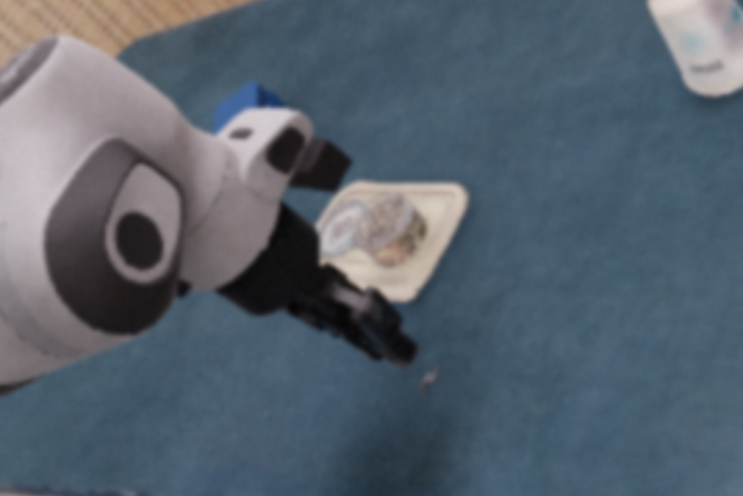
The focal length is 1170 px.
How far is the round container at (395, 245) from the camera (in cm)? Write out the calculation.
Real span ~ 5.9 cm
Edge pixels: (366, 253), (414, 205)
Apparent span = sqrt((414 - 366)**2 + (253 - 205)**2) = 68 px
Distance = focal length * real span / apparent span = 1170 * 5.9 / 68 = 101.5 cm
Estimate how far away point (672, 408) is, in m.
0.772
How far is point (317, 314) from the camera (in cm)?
80.2
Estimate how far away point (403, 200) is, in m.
1.025
